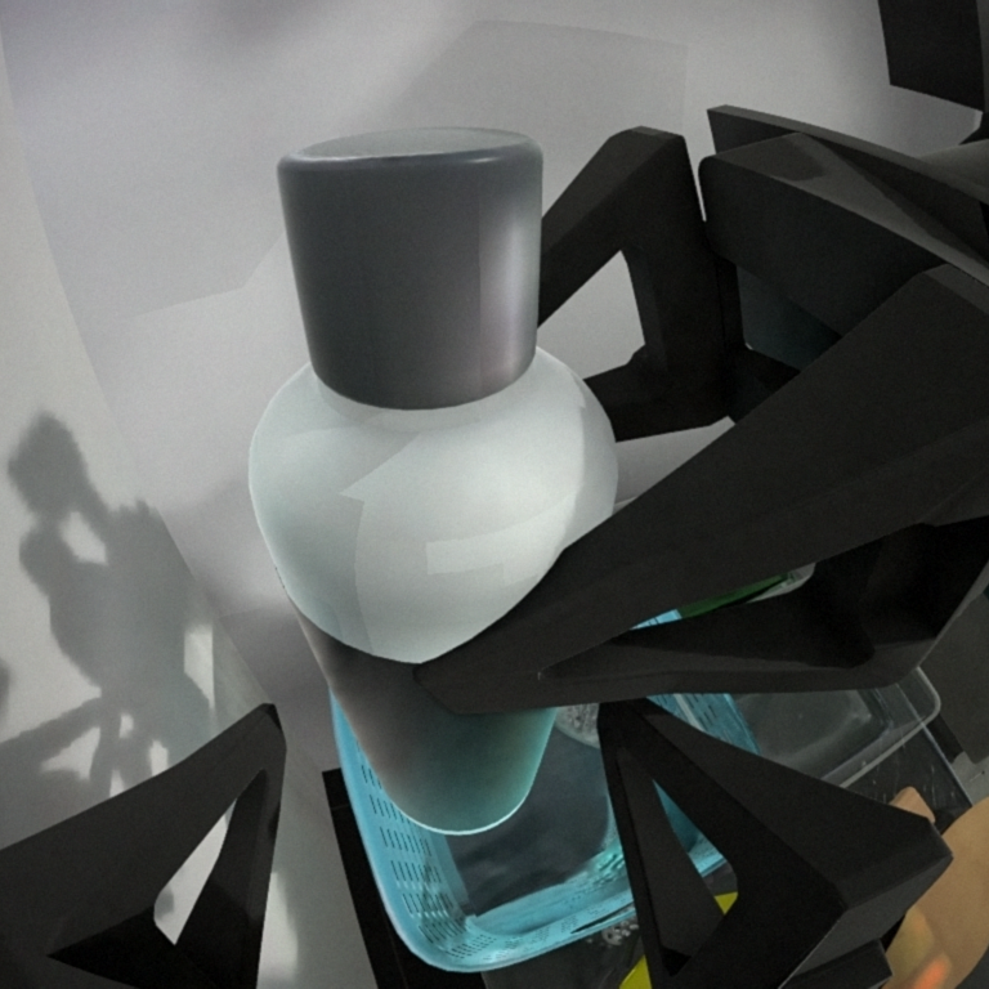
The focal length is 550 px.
<question>Estimate the distance from the fingertips to the surface at column 585, row 733. (Unit: centimeters) Return JSON.</question>
<answer>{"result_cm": 22.9}</answer>
<question>What's the spacing between the jaw tips and the surface at column 627, row 144 in centimeters? Return JSON.</question>
<answer>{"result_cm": 12.0}</answer>
<question>How far must the end effector travel sideways and vertically to aim directly at the surface at column 764, row 345 in centimeters? Return JSON. Positive means right and up.</question>
<answer>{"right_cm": 8.5, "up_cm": 7.7}</answer>
